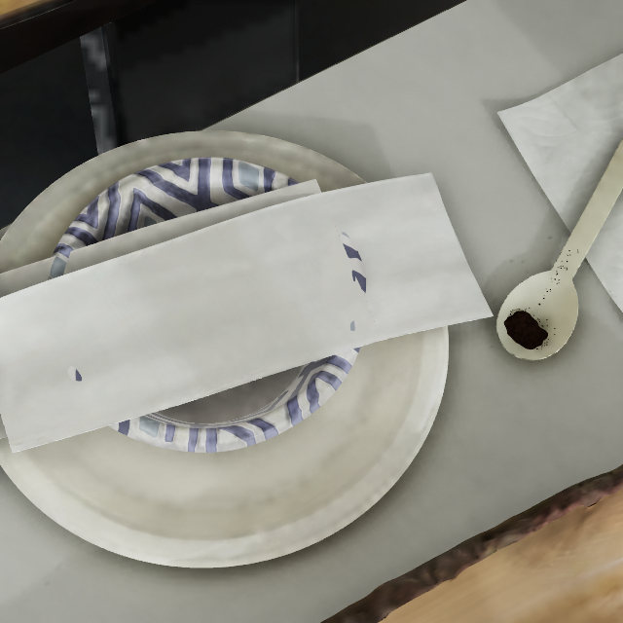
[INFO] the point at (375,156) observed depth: 120.4 centimetres
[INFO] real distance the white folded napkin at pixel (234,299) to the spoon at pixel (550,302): 15.5 centimetres
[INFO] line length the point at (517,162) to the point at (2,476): 29.6 centimetres
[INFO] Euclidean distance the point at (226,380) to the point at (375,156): 16.2 centimetres
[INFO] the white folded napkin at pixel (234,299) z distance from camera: 112.1 centimetres
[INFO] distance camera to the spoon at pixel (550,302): 116.4 centimetres
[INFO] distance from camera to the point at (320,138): 120.8 centimetres
